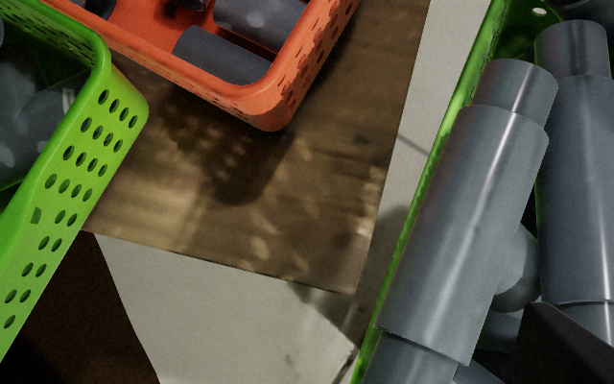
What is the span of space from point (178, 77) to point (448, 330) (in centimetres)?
18.1

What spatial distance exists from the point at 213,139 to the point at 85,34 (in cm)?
9.9

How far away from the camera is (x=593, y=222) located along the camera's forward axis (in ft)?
0.796

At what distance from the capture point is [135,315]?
0.570 m

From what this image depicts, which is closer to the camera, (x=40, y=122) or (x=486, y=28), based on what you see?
(x=486, y=28)

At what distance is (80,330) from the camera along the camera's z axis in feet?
1.851

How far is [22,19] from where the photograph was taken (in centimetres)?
33.6

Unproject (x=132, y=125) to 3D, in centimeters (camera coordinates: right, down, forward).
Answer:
(-9.3, -3.6, 34.4)

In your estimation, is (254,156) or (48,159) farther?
(254,156)

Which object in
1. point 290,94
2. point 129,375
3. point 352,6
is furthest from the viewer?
point 129,375

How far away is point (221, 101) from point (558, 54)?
0.521 ft

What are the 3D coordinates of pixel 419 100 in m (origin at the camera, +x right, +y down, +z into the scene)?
(0.103, -0.083, 0.584)

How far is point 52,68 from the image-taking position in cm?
37.1

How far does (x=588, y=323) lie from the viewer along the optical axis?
234mm

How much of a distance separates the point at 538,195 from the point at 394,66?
0.127 meters

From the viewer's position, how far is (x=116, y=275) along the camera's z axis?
577 mm

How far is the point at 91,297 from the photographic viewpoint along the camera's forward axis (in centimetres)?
56.8
